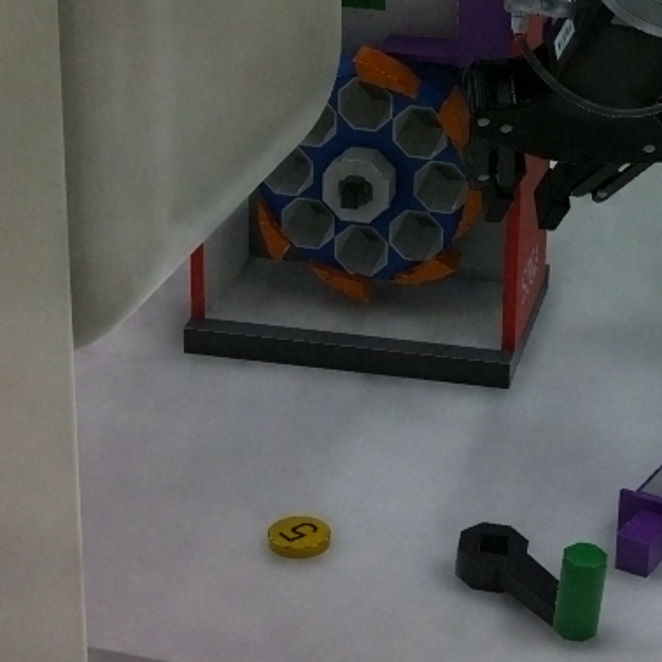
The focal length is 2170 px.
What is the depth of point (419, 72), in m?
0.99
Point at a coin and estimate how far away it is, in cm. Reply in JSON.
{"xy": [289, 538], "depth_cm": 83.1}
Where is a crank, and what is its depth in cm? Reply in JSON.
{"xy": [512, 570], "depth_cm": 80.2}
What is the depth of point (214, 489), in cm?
87.4
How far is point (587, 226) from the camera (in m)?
1.14
